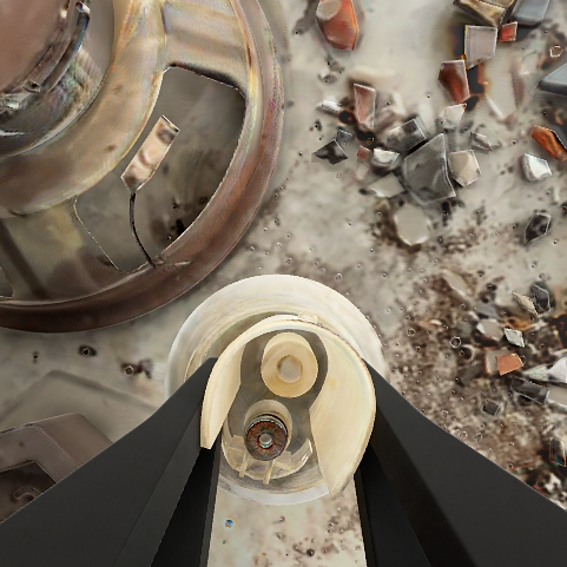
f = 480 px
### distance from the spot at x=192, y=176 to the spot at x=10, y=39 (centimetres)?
9.5cm

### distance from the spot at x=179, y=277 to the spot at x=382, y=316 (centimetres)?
9.2cm

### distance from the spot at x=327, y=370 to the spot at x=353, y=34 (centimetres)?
15.7cm

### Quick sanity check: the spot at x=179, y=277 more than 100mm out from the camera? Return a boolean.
true

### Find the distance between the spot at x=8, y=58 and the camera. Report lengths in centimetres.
13.1cm

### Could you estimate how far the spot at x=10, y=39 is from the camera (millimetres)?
131mm

